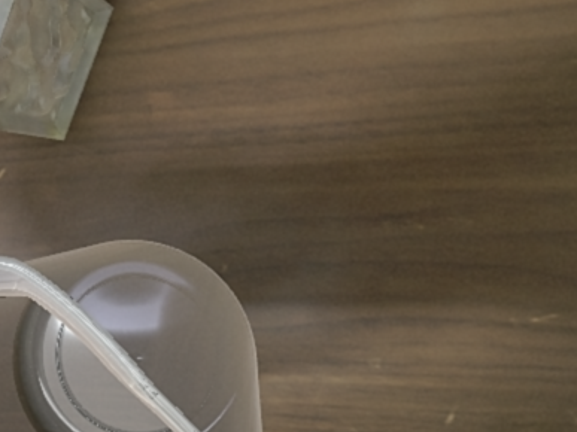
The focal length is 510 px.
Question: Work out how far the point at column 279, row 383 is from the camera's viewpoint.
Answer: 188 mm.

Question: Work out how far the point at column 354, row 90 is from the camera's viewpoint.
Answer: 179 mm.

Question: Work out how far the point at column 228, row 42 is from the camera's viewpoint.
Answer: 180 mm.

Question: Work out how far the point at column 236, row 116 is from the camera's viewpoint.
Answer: 182 mm.

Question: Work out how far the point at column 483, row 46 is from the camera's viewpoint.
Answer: 176 mm.

